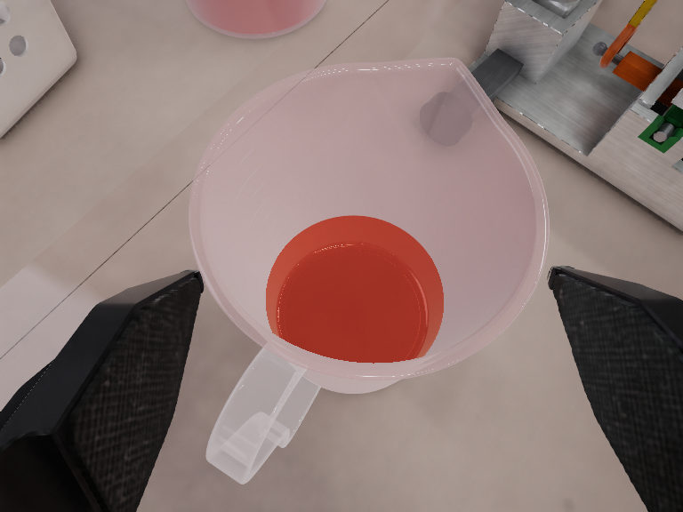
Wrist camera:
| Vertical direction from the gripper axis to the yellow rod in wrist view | up |
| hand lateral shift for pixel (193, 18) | left 8.9 centimeters |
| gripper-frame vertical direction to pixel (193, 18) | up |
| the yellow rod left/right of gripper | right |
